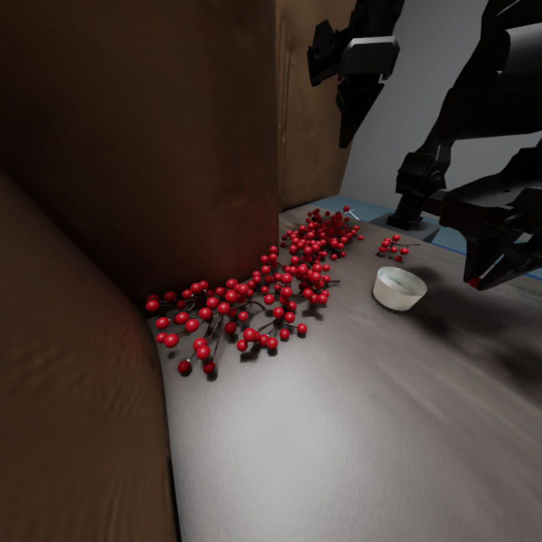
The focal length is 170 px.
[request] how much further is pixel (325, 336) than pixel (43, 219) from the cam
[reply] Pixel (325, 336) is 0.080 metres farther back.
[request] I need to know if the berry spray seen at (231, 329) is closer than 0.3 metres to the camera.
[reply] yes
[request] Next, the distance between the small white cup seen at (392, 293) and the berry spray seen at (231, 329).
[reply] Close to 0.218 metres.
[request] Range to pixel (452, 348)?
[reply] I'd estimate 0.198 metres.
